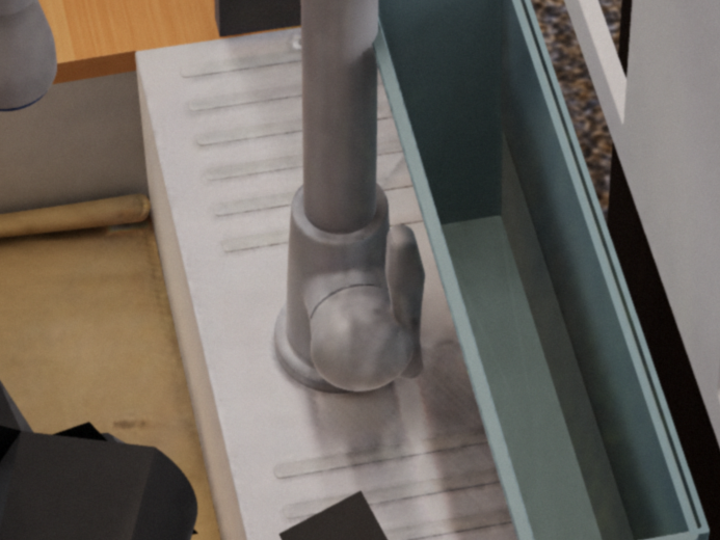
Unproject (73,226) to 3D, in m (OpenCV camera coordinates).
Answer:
(-0.119, -0.018, 1.451)

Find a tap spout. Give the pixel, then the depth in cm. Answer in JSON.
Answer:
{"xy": [347, 57], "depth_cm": 116.1}

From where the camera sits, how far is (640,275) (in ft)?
5.790

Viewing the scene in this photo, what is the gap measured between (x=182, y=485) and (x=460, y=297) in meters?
0.279

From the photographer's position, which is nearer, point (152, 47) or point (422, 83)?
point (422, 83)

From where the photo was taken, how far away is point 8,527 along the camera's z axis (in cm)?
79.5

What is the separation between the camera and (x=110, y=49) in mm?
1393

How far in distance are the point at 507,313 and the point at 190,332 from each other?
158mm

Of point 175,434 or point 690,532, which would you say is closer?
point 690,532

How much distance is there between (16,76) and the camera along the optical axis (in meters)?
1.172

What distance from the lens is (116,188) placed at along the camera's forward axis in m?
1.453

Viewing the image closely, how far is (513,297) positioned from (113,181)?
0.261 m

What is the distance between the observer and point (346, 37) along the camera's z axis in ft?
3.783

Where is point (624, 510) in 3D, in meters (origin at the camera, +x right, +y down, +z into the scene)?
(0.085, 0.077, 1.127)

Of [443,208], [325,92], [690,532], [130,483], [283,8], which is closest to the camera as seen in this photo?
[130,483]

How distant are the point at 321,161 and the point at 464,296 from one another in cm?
8.0

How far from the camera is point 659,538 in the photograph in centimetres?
103.4

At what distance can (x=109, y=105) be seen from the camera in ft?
4.639
